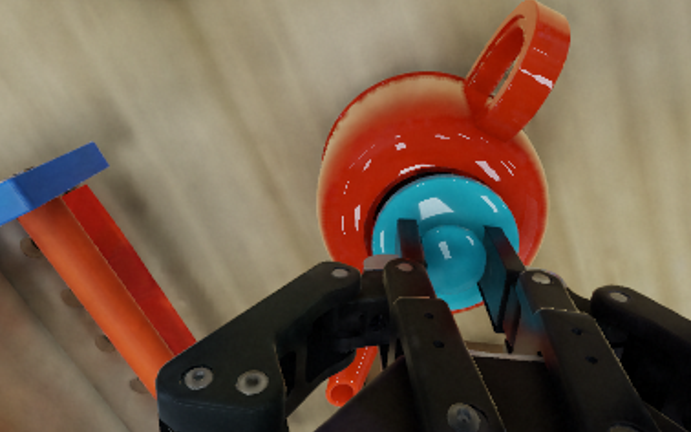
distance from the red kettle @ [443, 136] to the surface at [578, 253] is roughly 157 mm
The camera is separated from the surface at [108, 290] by 228 mm.
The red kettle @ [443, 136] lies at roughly 166 mm from the camera.
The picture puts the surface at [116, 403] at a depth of 340 mm.
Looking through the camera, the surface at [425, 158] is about 167 mm away.
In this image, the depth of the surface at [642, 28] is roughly 217 mm.
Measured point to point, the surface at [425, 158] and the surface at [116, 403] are 305 mm apart.
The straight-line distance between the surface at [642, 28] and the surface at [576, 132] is 58 mm.
